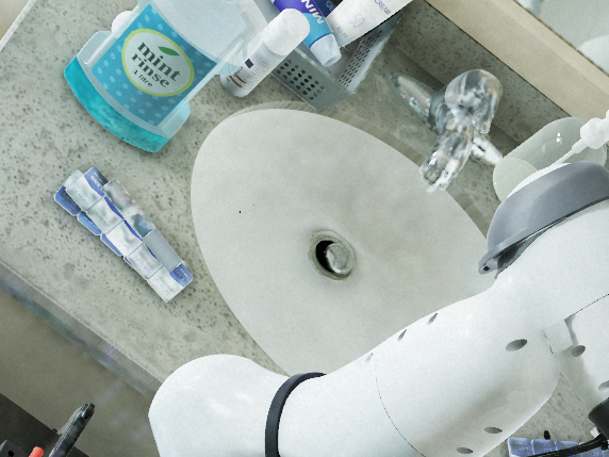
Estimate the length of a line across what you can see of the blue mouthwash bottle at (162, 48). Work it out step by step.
Physical size ≈ 9.7 cm
Endpoints: (128, 15), (202, 87)
Apparent size = √((202 - 128)² + (87 - 15)²) = 103 px
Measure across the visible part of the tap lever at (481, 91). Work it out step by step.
Physical size ≈ 4.8 cm
Endpoints: (466, 110), (495, 76)
Apparent size = √((495 - 466)² + (110 - 76)²) = 45 px
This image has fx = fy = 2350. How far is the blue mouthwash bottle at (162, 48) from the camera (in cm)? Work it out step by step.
Depth = focal length · physical size / apparent size = 2350 · 9.7 / 103 = 221.3 cm
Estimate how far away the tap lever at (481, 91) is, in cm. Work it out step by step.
Depth = focal length · physical size / apparent size = 2350 · 4.8 / 45 = 250.7 cm
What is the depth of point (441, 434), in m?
1.673
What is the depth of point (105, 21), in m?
2.358
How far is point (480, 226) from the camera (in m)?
2.506
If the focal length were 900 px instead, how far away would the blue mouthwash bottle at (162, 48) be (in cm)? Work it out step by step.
Depth = focal length · physical size / apparent size = 900 · 9.7 / 103 = 84.8 cm
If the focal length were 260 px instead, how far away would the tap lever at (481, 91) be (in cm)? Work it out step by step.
Depth = focal length · physical size / apparent size = 260 · 4.8 / 45 = 27.7 cm
